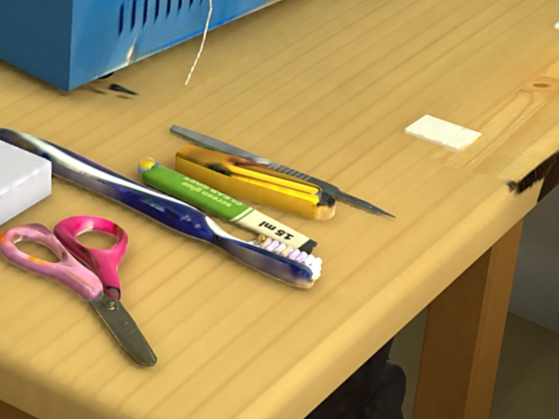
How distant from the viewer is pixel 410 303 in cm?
81.0

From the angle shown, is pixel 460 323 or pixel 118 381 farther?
pixel 460 323

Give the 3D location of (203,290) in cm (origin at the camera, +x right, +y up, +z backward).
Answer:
(-3.5, -3.7, -78.3)

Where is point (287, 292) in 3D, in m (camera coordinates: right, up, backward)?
(0.004, -0.038, -0.787)

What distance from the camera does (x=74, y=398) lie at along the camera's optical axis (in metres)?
0.72

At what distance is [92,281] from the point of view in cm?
76.6

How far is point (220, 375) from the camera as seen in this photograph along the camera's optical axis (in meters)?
0.73

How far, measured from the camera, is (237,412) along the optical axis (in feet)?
2.32

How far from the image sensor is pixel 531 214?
6.757ft

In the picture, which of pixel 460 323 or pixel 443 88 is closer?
pixel 443 88

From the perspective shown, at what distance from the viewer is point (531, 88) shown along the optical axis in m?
0.99

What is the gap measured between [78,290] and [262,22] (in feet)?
1.04

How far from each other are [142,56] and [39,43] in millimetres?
66

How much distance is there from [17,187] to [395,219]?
0.19 m

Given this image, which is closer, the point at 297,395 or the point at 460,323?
the point at 297,395

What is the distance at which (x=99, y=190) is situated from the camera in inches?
33.14

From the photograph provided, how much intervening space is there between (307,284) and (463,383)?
383mm
